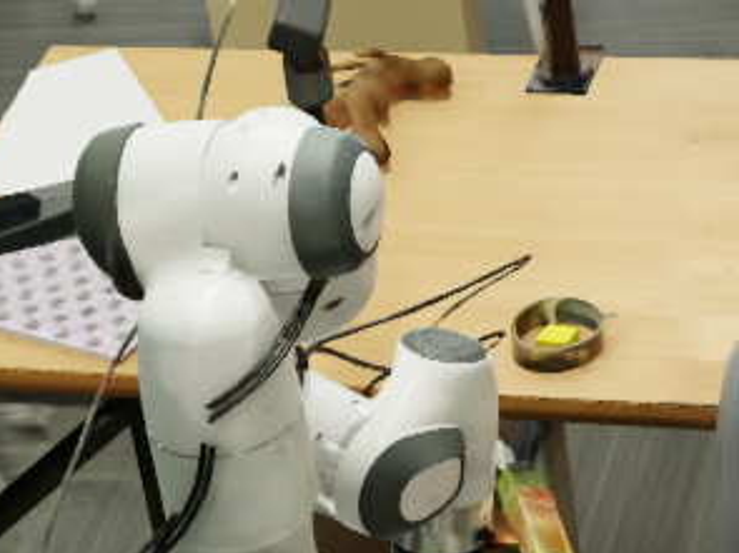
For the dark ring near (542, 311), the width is 0.08 meters.
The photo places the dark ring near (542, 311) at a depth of 3.46 meters.
